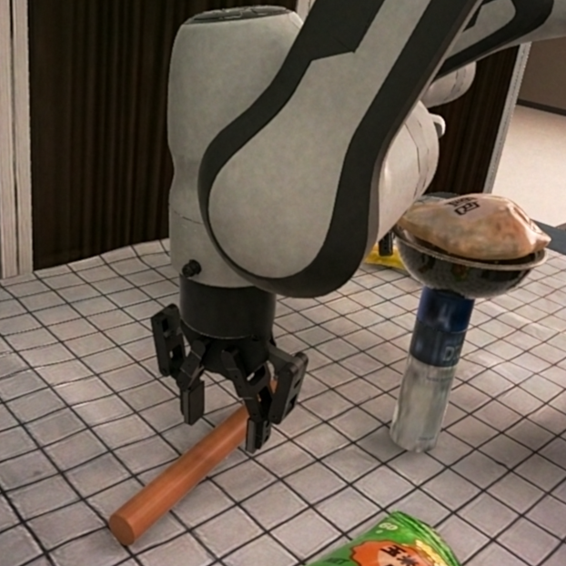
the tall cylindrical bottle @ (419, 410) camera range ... 626 mm
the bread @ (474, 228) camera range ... 529 mm
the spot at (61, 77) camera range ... 874 mm
